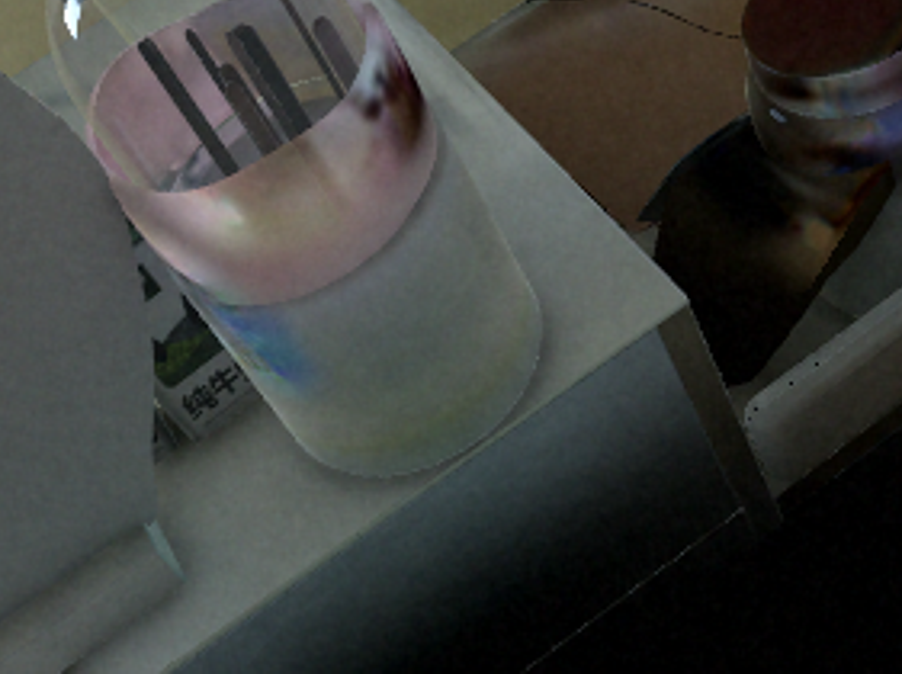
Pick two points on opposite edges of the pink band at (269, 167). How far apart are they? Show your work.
Actual size ≈ 10.5 cm
Opposite edges: (145, 240), (416, 82)
Size in the image = sqrt((416 - 145)^2 + (240 - 82)^2) = 314 px
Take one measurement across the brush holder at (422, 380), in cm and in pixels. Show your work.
Actual size ≈ 10.7 cm
Opposite edges: (261, 394), (506, 242)
Size in the image = sqrt((506 - 261)^2 + (394 - 242)^2) = 288 px
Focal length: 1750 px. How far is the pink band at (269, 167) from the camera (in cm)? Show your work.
Depth = focal length * actual size / size in the image = 1750 * 10.5 / 314 = 58.5 cm
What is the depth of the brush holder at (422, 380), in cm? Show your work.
Depth = focal length * actual size / size in the image = 1750 * 10.7 / 288 = 65.0 cm
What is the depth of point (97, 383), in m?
0.616
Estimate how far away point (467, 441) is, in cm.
66.4
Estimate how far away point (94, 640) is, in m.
0.658
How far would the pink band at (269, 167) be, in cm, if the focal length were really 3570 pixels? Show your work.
Depth = focal length * actual size / size in the image = 3570 * 10.5 / 314 = 119.4 cm
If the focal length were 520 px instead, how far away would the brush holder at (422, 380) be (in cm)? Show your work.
Depth = focal length * actual size / size in the image = 520 * 10.7 / 288 = 19.3 cm
